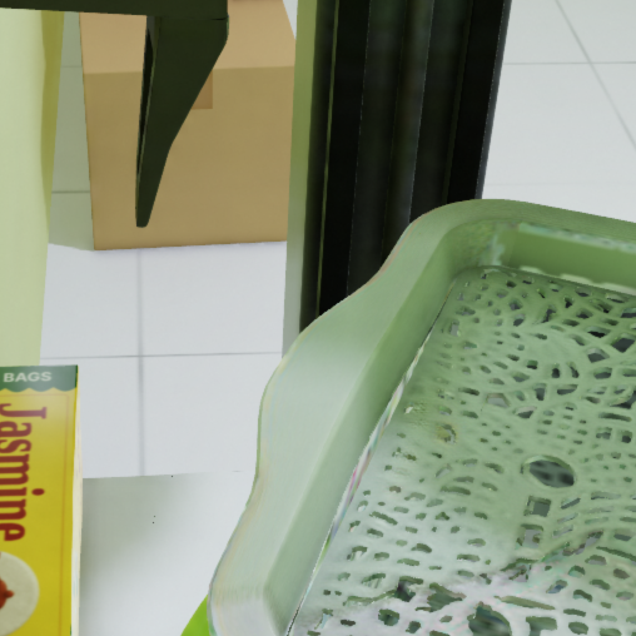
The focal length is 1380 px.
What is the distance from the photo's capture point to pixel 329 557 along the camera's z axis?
29.2 cm

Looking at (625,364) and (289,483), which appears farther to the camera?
(625,364)

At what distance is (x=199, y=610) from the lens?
0.40 m

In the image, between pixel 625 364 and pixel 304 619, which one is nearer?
pixel 304 619

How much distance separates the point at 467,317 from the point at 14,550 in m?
0.17

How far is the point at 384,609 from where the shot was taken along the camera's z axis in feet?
0.92

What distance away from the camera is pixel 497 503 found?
308 millimetres

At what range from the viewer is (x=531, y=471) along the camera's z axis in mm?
426

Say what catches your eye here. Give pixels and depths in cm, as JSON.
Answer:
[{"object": "perforated plastic container", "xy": [307, 392], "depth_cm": 31.5}]

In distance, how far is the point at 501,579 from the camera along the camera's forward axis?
0.29 m

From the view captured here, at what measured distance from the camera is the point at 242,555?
0.28 meters

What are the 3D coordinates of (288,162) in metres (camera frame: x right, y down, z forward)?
(-0.041, -0.215, 1.938)

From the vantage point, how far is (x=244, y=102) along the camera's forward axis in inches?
73.64

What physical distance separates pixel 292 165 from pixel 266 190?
109.6cm

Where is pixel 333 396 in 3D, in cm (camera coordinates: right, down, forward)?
(0.4, 1.8, 31.5)

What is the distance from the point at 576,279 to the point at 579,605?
4.67 inches

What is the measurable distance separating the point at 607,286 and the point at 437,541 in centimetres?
11.1

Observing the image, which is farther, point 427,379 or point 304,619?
point 427,379
